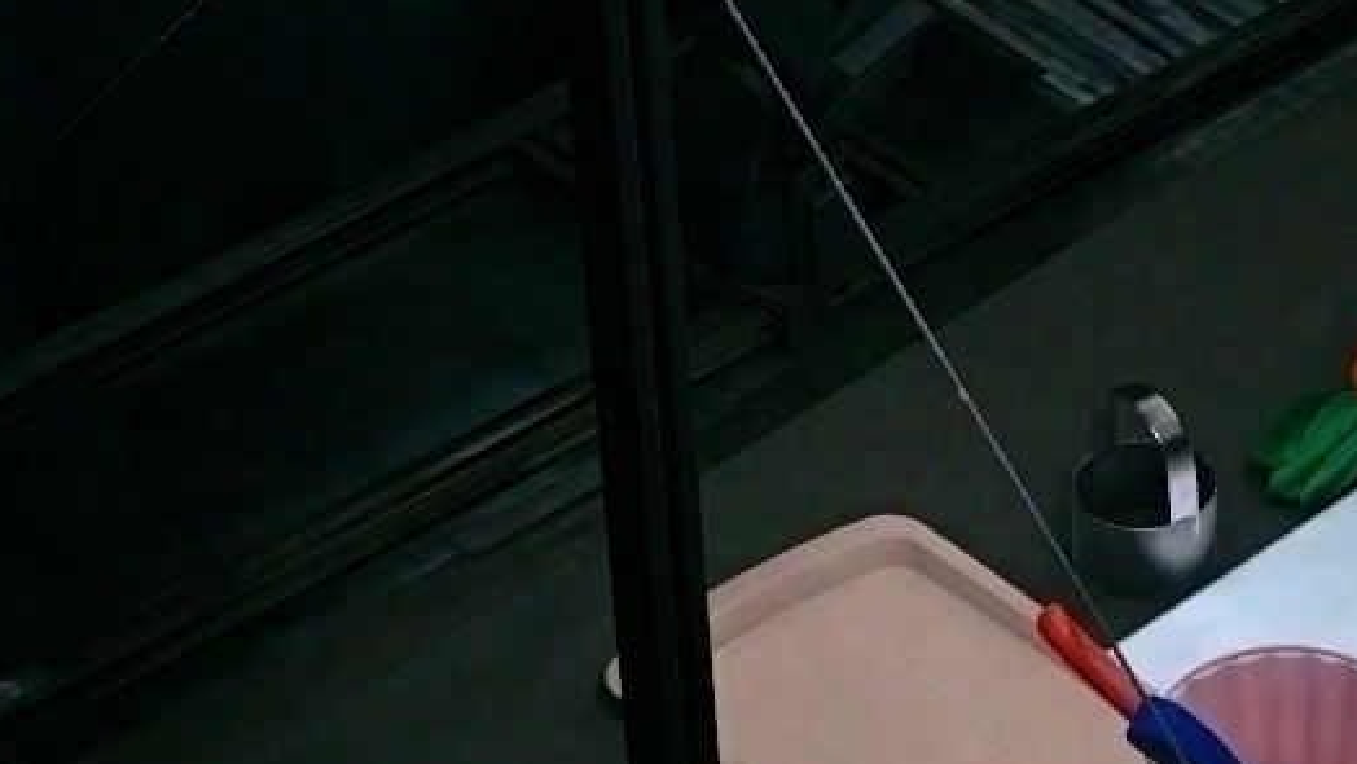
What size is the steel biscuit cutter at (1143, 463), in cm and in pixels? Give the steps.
Real size ≈ 8.4 cm
Edges: (1143, 383), (1143, 600)
Size in the image = 600 − 383 = 217 px
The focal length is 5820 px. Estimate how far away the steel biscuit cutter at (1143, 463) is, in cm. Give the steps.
Distance = focal length × real size ÷ size in the image = 5820 × 8.4 ÷ 217 = 225.3 cm
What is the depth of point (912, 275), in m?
2.36
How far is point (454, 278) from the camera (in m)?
2.37
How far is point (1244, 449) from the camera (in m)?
2.26
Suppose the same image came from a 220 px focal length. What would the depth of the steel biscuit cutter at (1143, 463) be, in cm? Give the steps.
Distance = focal length × real size ÷ size in the image = 220 × 8.4 ÷ 217 = 8.5 cm
